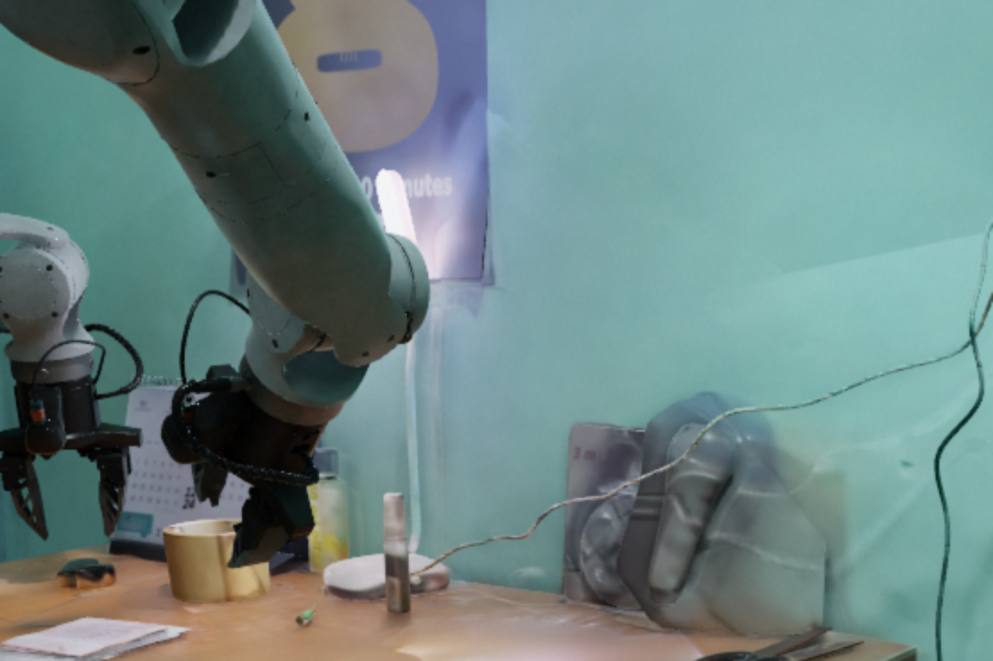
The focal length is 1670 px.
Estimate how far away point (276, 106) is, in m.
0.889
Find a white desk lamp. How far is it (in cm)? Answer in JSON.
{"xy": [339, 583], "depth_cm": 157.3}
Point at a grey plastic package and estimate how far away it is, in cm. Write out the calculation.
Pixel: (716, 525)
Edges: (648, 617), (795, 503)
Apparent size = sqrt((795 - 648)^2 + (617 - 503)^2) = 186 px
Physical size ≈ 16.0 cm
Depth = focal length * physical size / apparent size = 1670 * 16.0 / 186 = 143.7 cm
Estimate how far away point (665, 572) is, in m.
1.422
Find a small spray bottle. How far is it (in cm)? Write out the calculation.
Pixel: (402, 595)
Edges: (395, 535), (399, 612)
Apparent size = sqrt((399 - 395)^2 + (612 - 535)^2) = 77 px
Physical size ≈ 7.1 cm
Depth = focal length * physical size / apparent size = 1670 * 7.1 / 77 = 154.0 cm
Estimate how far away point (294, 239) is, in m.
0.950
